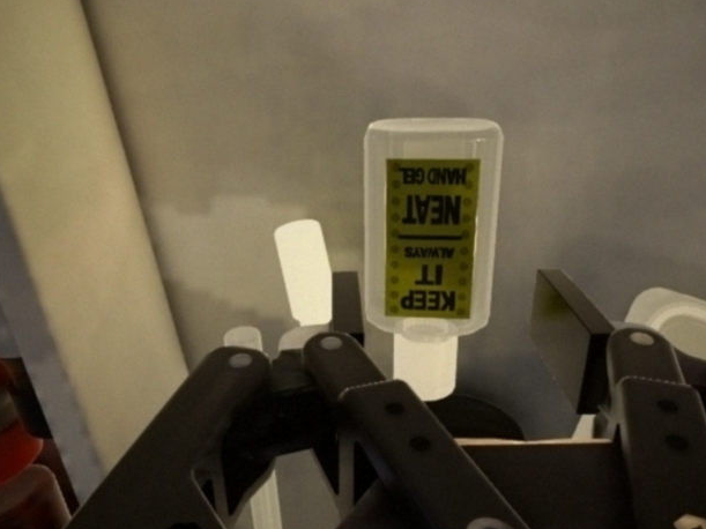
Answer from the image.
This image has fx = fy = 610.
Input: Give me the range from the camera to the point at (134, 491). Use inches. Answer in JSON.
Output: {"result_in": 3.4}
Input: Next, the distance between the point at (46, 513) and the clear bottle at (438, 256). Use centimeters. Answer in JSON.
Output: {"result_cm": 20.0}
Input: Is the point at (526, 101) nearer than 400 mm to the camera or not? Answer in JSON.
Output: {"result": true}
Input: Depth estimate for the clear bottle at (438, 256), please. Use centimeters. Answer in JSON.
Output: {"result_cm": 19.4}
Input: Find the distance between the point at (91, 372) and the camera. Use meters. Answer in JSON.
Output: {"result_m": 0.186}
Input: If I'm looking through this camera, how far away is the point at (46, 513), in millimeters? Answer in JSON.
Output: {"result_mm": 255}
